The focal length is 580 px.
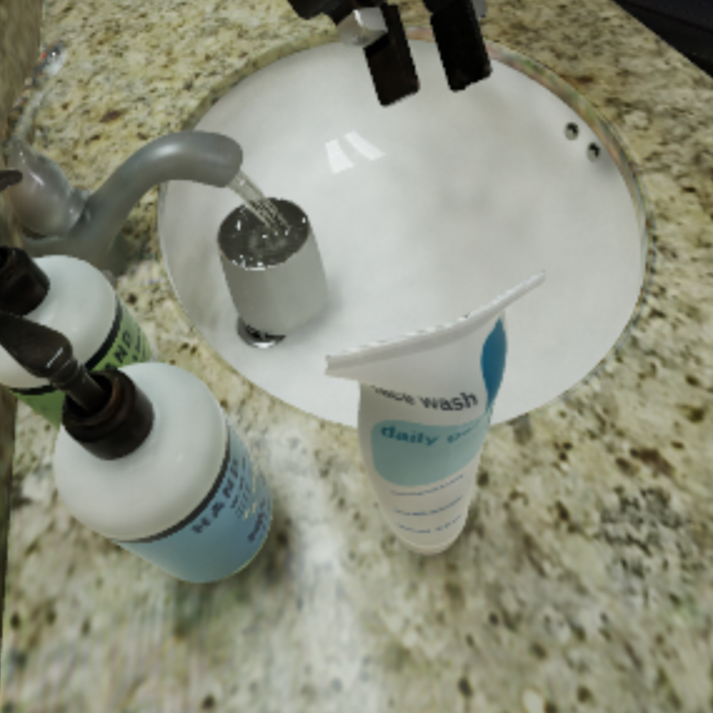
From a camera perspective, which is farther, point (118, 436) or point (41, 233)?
point (41, 233)

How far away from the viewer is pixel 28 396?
10.03 inches

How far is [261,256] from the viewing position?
44.5cm

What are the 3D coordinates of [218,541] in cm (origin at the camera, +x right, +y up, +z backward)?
(-6.0, -7.6, -25.4)

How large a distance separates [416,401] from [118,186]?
284 millimetres

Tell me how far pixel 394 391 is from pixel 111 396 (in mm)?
98

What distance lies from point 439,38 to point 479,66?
0.088ft

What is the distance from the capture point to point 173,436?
20.8cm

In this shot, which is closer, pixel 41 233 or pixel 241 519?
pixel 241 519

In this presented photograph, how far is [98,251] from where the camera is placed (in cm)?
38.1

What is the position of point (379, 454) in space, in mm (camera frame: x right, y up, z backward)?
(6, -31, -203)

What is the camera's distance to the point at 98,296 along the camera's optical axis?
25.2 cm

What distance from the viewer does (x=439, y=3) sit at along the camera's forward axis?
25.5 centimetres

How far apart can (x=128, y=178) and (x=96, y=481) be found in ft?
0.748

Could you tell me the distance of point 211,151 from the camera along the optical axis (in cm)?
35.7

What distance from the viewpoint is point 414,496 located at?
0.231 metres

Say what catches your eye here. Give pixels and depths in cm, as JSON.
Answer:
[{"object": "silver metal cup", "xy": [261, 286], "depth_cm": 46.0}, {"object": "tap handle", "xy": [48, 206], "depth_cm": 34.0}, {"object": "blue soap pump bottle", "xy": [196, 481], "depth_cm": 21.2}]
